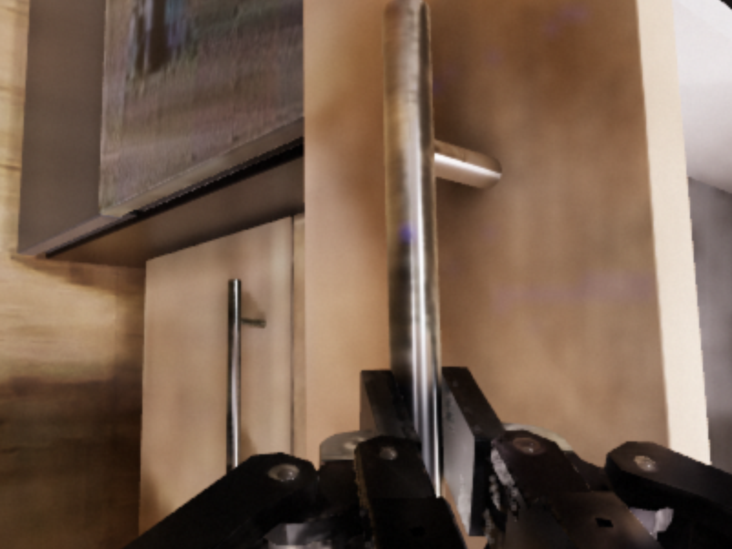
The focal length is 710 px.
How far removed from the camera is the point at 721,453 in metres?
0.398

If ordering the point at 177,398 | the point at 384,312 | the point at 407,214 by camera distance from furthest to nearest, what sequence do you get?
the point at 177,398 → the point at 384,312 → the point at 407,214

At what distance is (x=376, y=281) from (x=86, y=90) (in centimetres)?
58.2

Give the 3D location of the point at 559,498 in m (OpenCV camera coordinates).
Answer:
(0.027, 0.032, 0.103)

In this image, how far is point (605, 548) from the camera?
9.2 cm

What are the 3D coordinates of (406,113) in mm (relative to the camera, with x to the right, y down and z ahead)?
(9, -38, 170)

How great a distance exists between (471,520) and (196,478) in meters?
0.616

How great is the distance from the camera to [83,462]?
867 millimetres

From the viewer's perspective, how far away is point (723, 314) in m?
0.422

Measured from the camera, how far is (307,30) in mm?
263

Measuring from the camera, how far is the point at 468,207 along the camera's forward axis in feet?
0.655

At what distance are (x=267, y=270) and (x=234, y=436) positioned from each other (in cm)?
15.0

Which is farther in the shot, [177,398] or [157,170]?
[177,398]

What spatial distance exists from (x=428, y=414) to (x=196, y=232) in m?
0.601

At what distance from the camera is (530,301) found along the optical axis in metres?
0.182

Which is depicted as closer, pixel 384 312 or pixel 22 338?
pixel 384 312

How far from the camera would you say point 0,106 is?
0.852 m

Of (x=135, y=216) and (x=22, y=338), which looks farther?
(x=22, y=338)

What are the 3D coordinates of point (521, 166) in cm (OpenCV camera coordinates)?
(4.0, -2.8, 18.8)

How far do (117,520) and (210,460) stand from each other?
0.961 ft

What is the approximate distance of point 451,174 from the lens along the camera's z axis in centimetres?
18.2

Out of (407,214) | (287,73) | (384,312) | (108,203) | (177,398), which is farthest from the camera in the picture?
(177,398)

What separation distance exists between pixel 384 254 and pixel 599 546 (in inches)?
5.45
